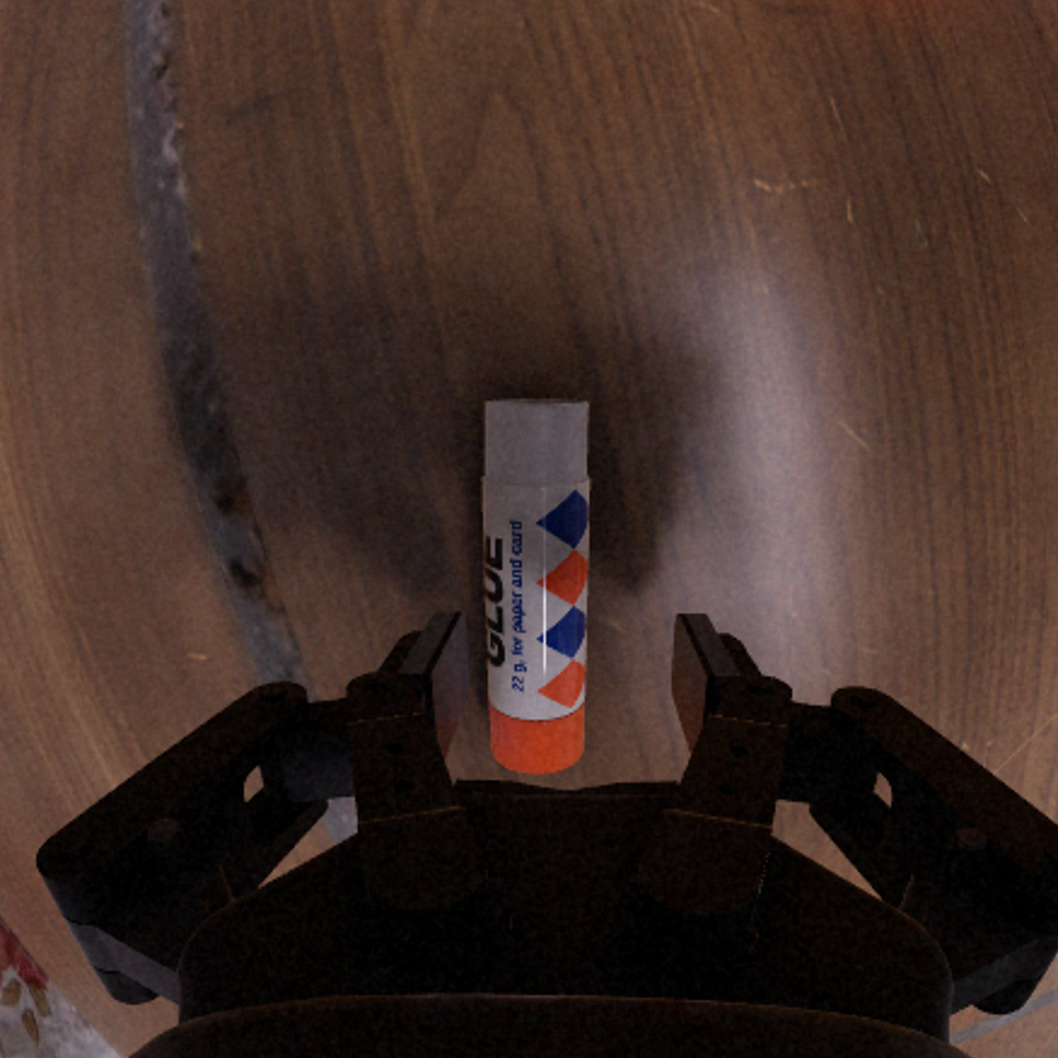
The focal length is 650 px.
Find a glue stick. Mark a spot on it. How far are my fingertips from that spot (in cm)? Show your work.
Where the fingertips would meet: at (570, 657), depth ≈ 15.3 cm
Glue stick: at (535, 701), depth ≈ 16.4 cm
Ahead = object depth - fingertip depth = 16.4 - 15.3 = 1.1 cm
Right of the fingertips ≈ -0.9 cm
Down from the fingertips ≈ 1.3 cm
Distance = √(ahead² + right² + down²) = √(1.1² + (-0.9)² + 1.3²) = 1.9 cm
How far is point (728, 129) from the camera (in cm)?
14.4
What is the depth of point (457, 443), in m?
0.17
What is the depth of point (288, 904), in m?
0.06
